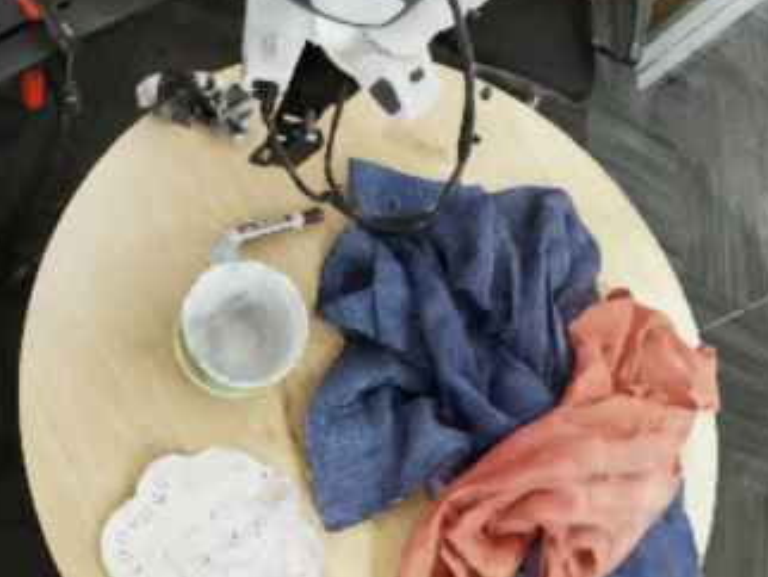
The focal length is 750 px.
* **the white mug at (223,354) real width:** 0.12 m.
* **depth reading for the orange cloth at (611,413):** 0.81 m.
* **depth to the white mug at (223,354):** 0.73 m.
